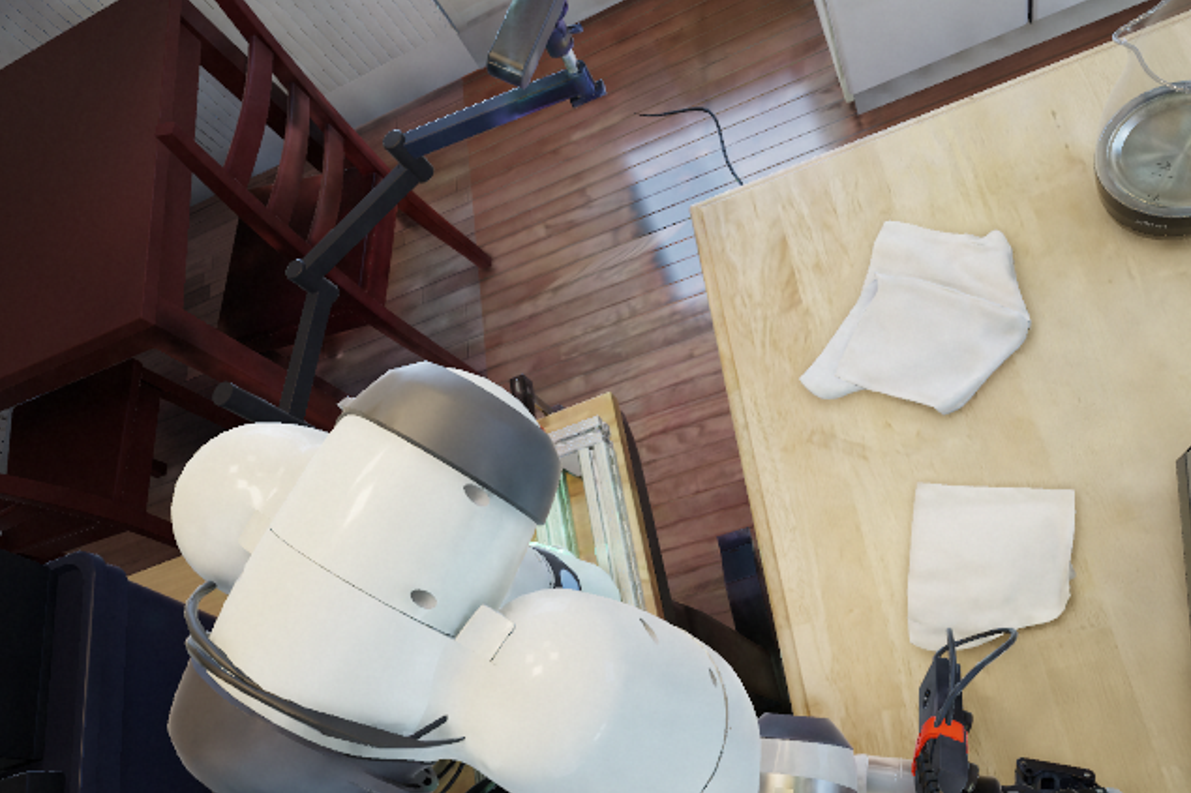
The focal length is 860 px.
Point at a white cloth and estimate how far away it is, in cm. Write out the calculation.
Location: (923, 334)
Edge pixels: (862, 289), (1000, 363)
Span in pixels = √((1000 − 862)² + (363 − 289)²) = 157 px
Real span ≈ 17.4 cm
Distance from the camera = focal length × real span / span in pixels = 860 × 17.4 / 157 = 95.3 cm
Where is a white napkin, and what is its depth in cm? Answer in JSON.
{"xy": [1017, 580], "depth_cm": 81.3}
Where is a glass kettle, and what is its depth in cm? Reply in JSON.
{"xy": [1182, 132], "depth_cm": 73.6}
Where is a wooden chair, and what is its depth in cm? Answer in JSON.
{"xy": [263, 231], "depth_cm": 169.1}
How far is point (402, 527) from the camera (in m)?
0.359
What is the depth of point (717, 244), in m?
1.074
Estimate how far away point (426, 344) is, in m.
2.139
